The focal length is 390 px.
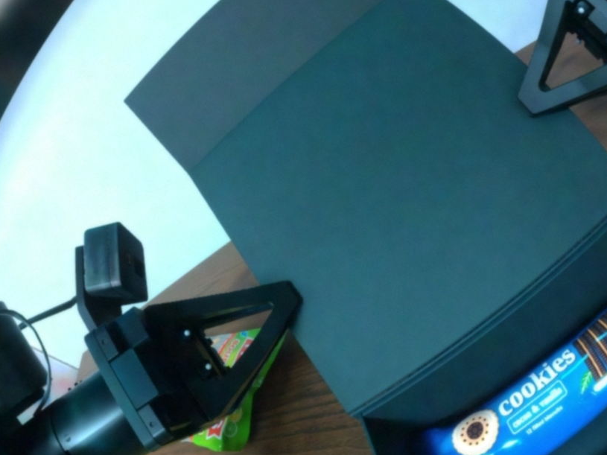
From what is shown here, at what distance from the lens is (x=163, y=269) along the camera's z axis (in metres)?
0.698

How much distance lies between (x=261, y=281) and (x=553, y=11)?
0.220 m

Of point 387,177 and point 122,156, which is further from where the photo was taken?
point 122,156

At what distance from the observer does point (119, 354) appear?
159mm

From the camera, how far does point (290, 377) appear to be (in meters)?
0.346

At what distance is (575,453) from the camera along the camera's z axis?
0.534 ft

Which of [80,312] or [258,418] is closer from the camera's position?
[80,312]

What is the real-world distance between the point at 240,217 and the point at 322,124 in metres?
0.073

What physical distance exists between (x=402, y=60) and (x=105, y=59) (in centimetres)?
40.0

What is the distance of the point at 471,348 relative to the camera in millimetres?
181

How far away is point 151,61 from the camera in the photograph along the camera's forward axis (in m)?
0.447

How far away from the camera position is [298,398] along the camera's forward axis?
0.326m

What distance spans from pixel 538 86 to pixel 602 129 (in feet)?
0.575

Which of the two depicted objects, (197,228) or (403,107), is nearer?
(403,107)

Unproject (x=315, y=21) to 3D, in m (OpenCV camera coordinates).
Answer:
(0.009, -0.131, 0.228)

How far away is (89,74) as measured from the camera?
0.442 metres

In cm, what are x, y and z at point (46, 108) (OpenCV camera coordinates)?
(-35.9, -18.1, 46.1)
